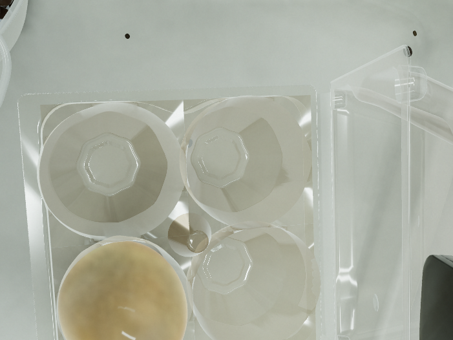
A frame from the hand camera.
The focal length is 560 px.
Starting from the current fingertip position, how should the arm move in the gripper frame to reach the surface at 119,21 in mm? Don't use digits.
left: thirty-four millimetres, then up: seventy-six millimetres, then forward: one hundred sixteen millimetres
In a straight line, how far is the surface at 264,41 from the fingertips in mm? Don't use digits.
one hundred fifty-one millimetres
